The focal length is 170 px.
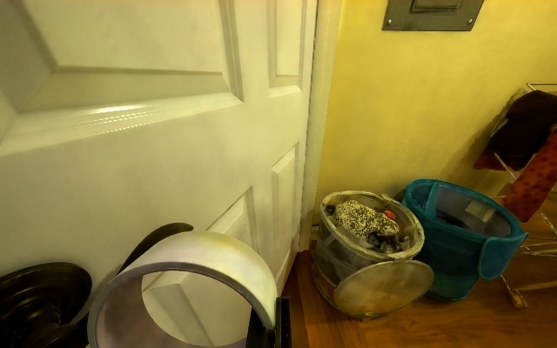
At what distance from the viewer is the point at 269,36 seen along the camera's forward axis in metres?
0.343

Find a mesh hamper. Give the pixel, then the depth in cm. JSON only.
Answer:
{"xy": [387, 287], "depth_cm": 68.7}

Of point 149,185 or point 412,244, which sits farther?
point 412,244

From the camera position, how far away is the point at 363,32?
0.665m

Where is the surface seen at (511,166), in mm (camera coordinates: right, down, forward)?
(1240, -39, 887)

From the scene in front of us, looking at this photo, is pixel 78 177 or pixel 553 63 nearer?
pixel 78 177

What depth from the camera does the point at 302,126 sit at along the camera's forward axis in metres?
0.661

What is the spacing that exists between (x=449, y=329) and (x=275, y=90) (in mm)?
1323

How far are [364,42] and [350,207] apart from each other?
29.51 inches

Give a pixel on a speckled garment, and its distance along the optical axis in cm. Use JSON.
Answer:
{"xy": [359, 221], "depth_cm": 83.7}

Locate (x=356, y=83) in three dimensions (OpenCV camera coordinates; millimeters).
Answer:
(353, -408, 755)

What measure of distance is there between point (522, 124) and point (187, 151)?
4.711ft

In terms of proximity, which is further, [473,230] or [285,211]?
[473,230]

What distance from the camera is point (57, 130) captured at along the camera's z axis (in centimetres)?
11.8

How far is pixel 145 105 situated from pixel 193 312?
0.329 m

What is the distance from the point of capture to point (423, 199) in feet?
2.865

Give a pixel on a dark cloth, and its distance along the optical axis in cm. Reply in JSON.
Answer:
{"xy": [522, 132], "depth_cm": 80.2}

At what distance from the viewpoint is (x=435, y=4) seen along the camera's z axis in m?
0.635

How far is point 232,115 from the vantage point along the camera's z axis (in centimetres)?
27.5

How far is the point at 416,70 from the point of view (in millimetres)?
749
